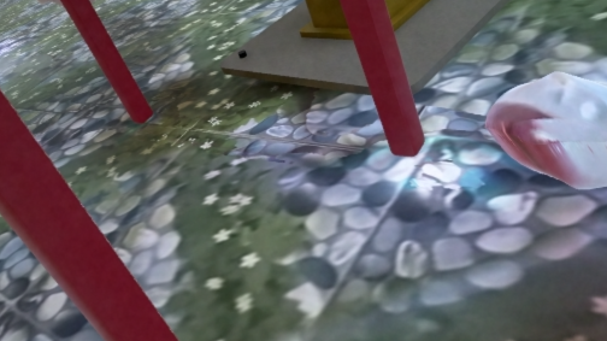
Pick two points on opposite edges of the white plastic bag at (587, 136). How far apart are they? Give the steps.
Real size ~ 10.1 cm
Edge pixels: (578, 188), (598, 80)
Size in pixels = sqrt((598 - 578)**2 + (188 - 80)**2) = 110 px
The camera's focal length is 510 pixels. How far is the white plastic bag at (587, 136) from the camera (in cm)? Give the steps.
Depth = focal length * real size / size in pixels = 510 * 10.1 / 110 = 46.8 cm
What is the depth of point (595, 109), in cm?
44.8
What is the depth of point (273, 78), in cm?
89.5
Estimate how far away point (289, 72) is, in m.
0.869
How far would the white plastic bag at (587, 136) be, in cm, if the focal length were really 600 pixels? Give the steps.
Depth = focal length * real size / size in pixels = 600 * 10.1 / 110 = 55.1 cm
